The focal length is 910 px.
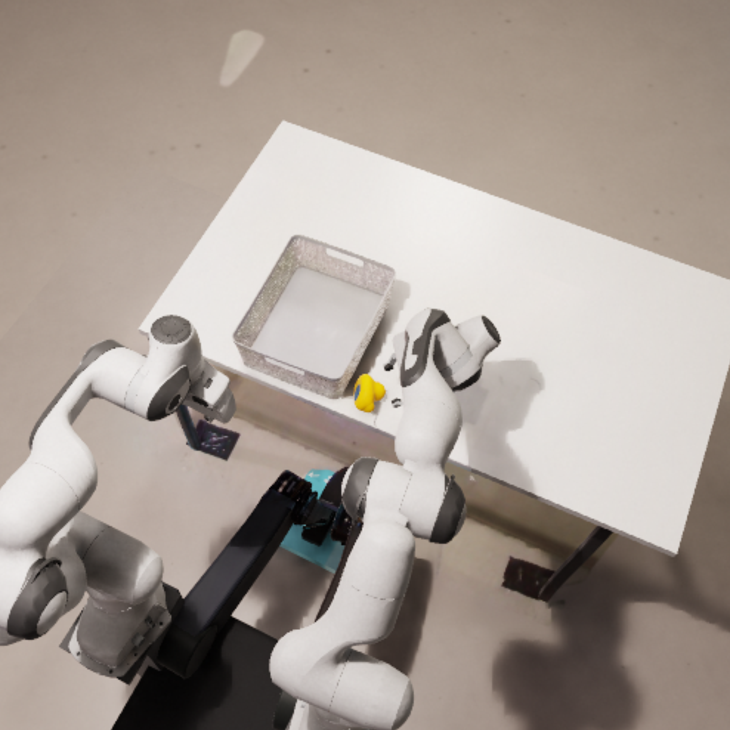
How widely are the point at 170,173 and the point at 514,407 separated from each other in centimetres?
188.8

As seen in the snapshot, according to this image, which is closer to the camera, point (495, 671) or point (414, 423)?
point (414, 423)

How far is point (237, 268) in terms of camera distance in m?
2.34

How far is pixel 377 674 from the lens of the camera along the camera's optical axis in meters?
1.55

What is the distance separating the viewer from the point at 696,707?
257.4cm

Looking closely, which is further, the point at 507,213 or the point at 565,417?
the point at 507,213

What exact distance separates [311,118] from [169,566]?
6.052ft

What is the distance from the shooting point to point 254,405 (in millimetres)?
2994

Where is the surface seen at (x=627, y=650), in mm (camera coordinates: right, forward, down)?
(751, 2643, 817)

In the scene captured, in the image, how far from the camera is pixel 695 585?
273.9 centimetres

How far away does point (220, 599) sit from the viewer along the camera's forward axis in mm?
2111

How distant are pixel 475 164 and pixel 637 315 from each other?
1.41 meters

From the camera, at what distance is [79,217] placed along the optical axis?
3348 millimetres

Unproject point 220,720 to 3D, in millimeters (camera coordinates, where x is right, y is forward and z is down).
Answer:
(-326, 2106, 803)

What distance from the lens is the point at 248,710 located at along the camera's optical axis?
83.38 inches

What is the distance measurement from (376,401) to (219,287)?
1.659ft

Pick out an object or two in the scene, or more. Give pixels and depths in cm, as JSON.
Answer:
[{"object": "grey container", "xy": [325, 339], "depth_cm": 223.8}]
